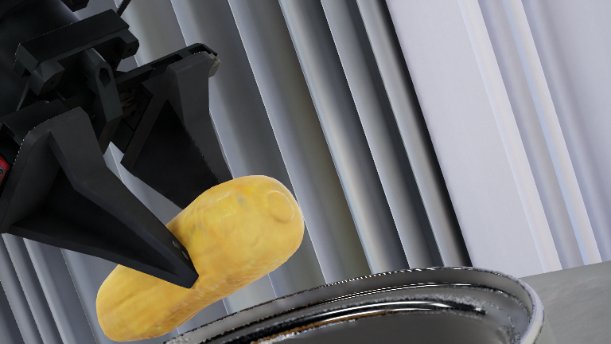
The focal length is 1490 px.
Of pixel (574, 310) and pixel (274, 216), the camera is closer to pixel (274, 216).
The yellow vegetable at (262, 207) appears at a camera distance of 0.564m.
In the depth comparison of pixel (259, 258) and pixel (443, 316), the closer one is pixel (259, 258).
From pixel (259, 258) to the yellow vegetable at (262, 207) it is 0.019m.
